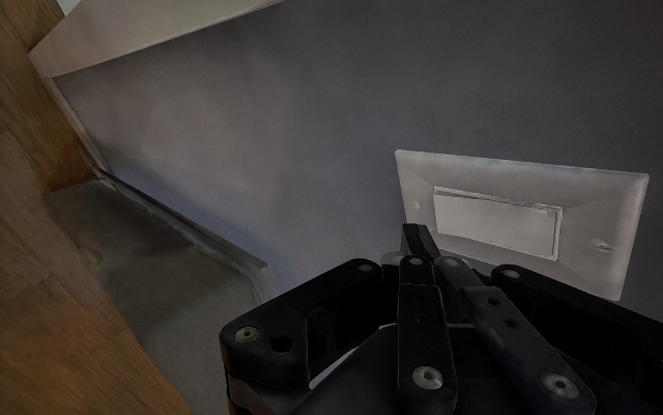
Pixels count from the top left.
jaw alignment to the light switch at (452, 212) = Right 29mm, then up 3mm.
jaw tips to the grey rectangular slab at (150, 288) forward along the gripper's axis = 200mm.
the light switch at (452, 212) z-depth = 202mm.
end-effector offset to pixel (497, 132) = Right 41mm, then up 52mm, then forward 20mm.
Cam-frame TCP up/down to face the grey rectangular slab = Down.
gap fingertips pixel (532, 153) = 71mm.
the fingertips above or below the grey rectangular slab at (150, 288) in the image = Above.
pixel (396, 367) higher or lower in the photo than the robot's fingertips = Lower.
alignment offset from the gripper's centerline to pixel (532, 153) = Right 55mm, then up 43mm.
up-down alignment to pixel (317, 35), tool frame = Up 103mm.
